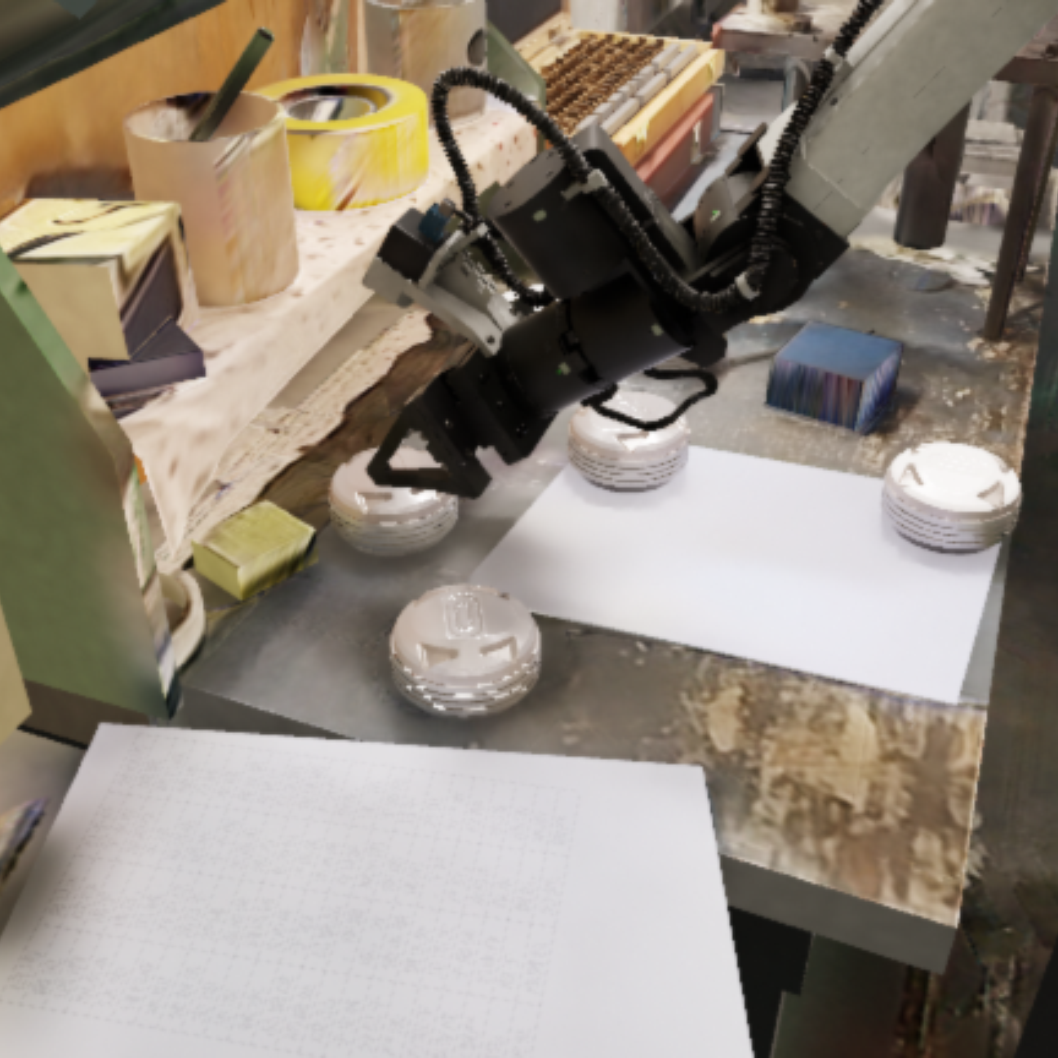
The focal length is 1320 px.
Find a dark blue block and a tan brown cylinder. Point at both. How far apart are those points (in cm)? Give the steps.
Dark blue block: pixel (821, 378), depth ~ 94.7 cm
Tan brown cylinder: pixel (219, 165), depth ~ 71.9 cm
Difference in the image plane ~ 39.7 cm
Depth difference = 94.7 - 71.9 = 22.8 cm
Total distance = sqrt(difference in the image plane**2 + depth difference**2) = sqrt(39.7**2 + 22.8**2) = 45.8 cm
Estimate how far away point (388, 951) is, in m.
0.603
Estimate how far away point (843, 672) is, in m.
0.740
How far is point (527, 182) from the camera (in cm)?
68.4
